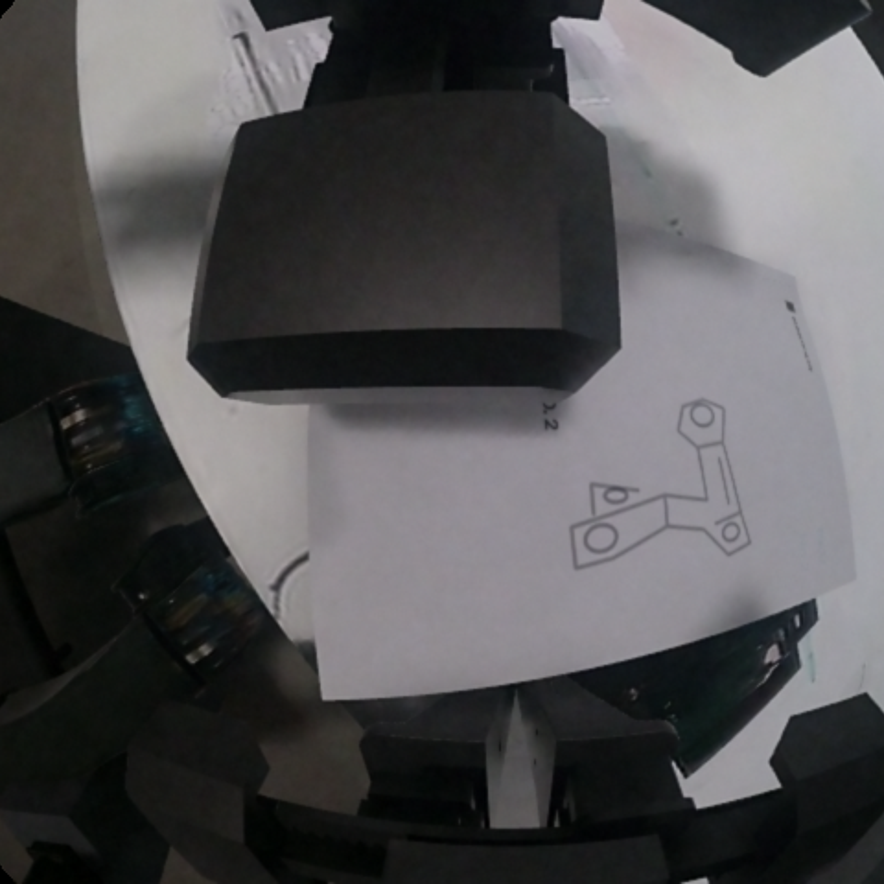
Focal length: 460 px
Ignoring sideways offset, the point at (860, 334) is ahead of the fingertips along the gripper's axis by 112 millimetres.
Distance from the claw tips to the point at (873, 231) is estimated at 386 millimetres.
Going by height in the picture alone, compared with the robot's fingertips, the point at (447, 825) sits lower.
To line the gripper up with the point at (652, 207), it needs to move 61 millimetres to the right.
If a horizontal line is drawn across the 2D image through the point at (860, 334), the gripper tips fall below it.
